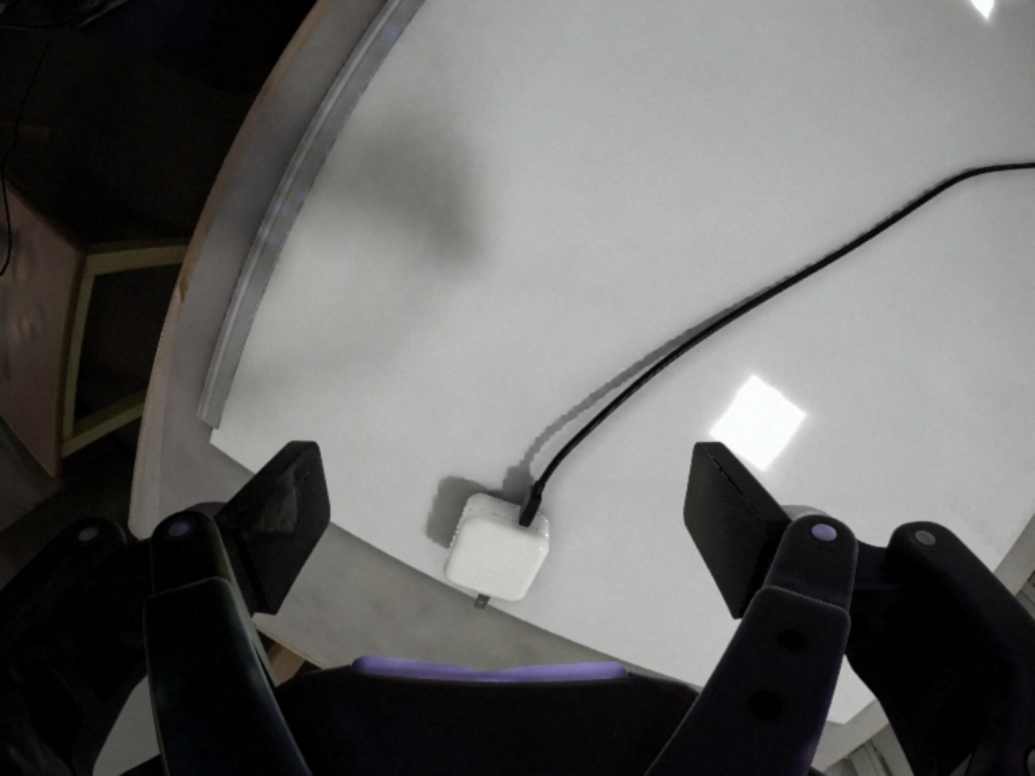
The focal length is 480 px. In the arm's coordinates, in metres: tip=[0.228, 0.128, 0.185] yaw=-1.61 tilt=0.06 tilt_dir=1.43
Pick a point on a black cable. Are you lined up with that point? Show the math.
Black cable: pixel (922, 200)
Spot straight below the gripper: (524, 358)
Offset right in the picture ≈ 0.215 m
Offset up in the picture ≈ 0.096 m
Picture right, in the arm's axes = (cos(yaw), sin(yaw)) = (cos(-1.61), sin(-1.61)) = (-0.039, -0.999)
Picture up, in the arm's axes = (-sin(yaw), cos(yaw)) = (0.999, -0.039)
Move = offset right · picture right + offset up · picture up = 0.215 · (-0.039, -0.999) + 0.096 · (0.999, -0.039) = (0.088, -0.219) m
Target = tip + move = (0.228, 0.128) + (0.088, -0.219) = (0.316, -0.091) m
Length of the move = √(0.088² + (-0.219)²) = 0.236 m
Lined up (within 0.02 m)? 0.236 ≥ 0.02, so no
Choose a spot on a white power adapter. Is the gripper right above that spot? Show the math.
White power adapter: pixel (475, 550)
Spot straight below the gripper: (524, 358)
Offset right in the picture ≈ -0.022 m
Offset up in the picture ≈ -0.089 m
Picture right, in the arm's axes = (cos(yaw), sin(yaw)) = (cos(-1.61), sin(-1.61)) = (-0.039, -0.999)
Picture up, in the arm's axes = (-sin(yaw), cos(yaw)) = (0.999, -0.039)
Move = offset right · picture right + offset up · picture up = -0.022 · (-0.039, -0.999) + (-0.089) · (0.999, -0.039) = (-0.088, 0.025) m
Target = tip + move = (0.228, 0.128) + (-0.088, 0.025) = (0.140, 0.153) m
Length of the move = √((-0.088)² + 0.025²) = 0.091 m
Lined up (within 0.02 m)? 0.091 ≥ 0.02, so no
